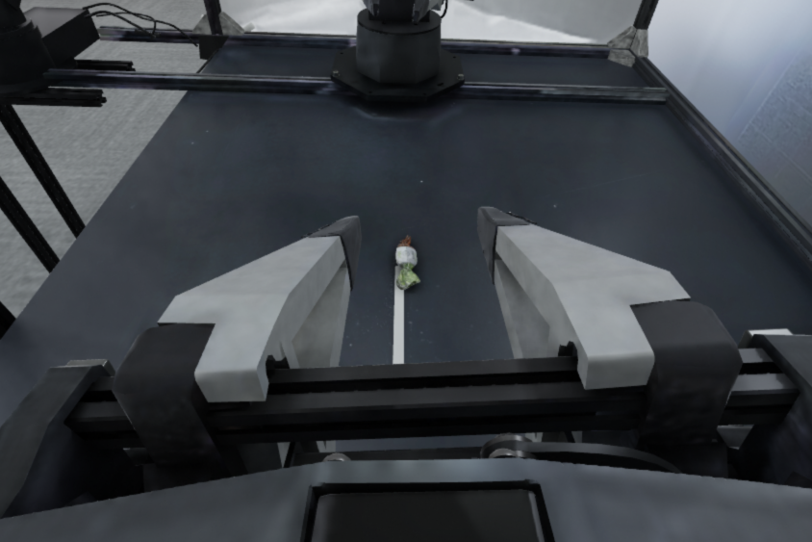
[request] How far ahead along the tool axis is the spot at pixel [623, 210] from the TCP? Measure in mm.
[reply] 299
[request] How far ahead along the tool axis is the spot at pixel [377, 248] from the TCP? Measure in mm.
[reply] 228
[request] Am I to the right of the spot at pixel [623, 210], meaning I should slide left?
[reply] no
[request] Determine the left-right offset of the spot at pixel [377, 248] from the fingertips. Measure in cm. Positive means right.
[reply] -3.4
